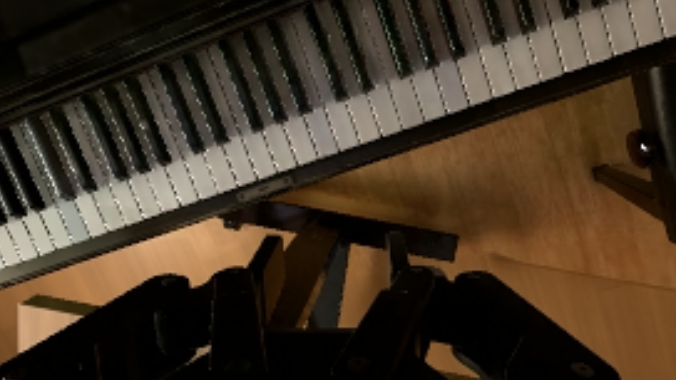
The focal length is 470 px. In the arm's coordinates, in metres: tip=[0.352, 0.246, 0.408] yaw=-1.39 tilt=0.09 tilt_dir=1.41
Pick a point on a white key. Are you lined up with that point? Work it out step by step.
White key: pixel (306, 147)
Where the gripper would land: (382, 147)
Error right in the image ≈ -0.079 m
Error up in the image ≈ 0.002 m
Image right, in the arm's axes = (cos(yaw), sin(yaw)) = (cos(-1.39), sin(-1.39)) = (0.180, -0.984)
Image up, in the arm's axes = (-sin(yaw), cos(yaw)) = (0.984, 0.180)
Move = error right * image right + error up * image up = -0.079 * (0.180, -0.984) + 0.002 * (0.984, 0.180) = (-0.012, 0.078) m
Goal = tip + move = (0.352, 0.246) + (-0.012, 0.078) = (0.340, 0.324) m
Length of the move = sqrt((-0.012)^2 + 0.078^2) = 0.079 m
Lined up (within 0.02 m)? 0.079 >= 0.02, so no
